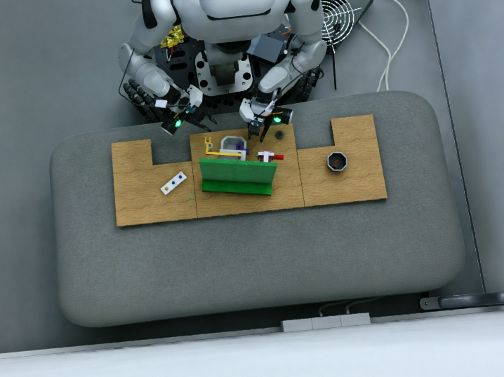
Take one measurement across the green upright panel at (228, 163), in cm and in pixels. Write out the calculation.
Physical size ≈ 19.3 cm
Edges: (199, 162), (276, 167)
Apparent size = √((276 − 199)² + (167 − 162)²) = 77 px
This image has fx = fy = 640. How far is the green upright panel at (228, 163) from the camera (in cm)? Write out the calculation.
Depth = focal length × physical size / apparent size = 640 × 19.3 / 77 = 160.4 cm
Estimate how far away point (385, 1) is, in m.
2.323
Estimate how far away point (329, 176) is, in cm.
180.2
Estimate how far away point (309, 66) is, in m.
1.696
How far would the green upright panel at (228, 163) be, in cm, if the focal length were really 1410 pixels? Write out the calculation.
Depth = focal length × physical size / apparent size = 1410 × 19.3 / 77 = 353.4 cm
